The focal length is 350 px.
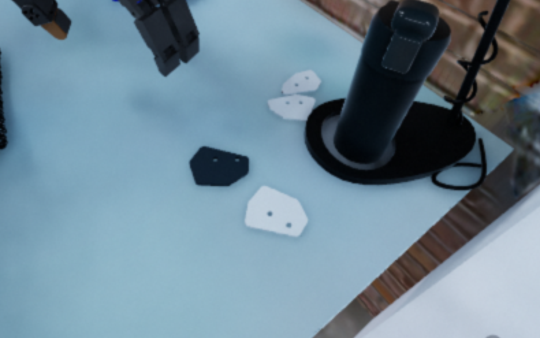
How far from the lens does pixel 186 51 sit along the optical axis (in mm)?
385

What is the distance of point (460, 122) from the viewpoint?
50.5 centimetres

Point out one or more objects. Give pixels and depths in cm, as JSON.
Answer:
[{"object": "black bottle", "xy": [378, 97], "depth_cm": 35.5}]

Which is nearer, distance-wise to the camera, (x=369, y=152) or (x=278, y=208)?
(x=278, y=208)

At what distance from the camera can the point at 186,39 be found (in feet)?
1.240

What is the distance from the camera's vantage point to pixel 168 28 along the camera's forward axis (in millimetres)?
349

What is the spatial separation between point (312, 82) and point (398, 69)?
242 millimetres

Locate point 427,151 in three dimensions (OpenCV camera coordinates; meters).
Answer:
(0.212, -0.026, 0.471)

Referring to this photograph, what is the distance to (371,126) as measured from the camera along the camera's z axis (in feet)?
1.279

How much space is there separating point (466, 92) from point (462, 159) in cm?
9.1

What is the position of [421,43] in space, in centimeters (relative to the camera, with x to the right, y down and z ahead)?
(13.1, -10.9, 28.9)

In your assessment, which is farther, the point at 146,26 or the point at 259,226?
the point at 259,226

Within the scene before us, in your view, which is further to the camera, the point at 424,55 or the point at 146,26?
the point at 146,26

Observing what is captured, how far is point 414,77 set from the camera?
32.8cm

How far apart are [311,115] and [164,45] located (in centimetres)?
22.2

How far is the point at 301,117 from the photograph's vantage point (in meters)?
0.494

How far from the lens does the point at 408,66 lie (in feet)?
1.003

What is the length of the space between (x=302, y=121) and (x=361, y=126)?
0.114m
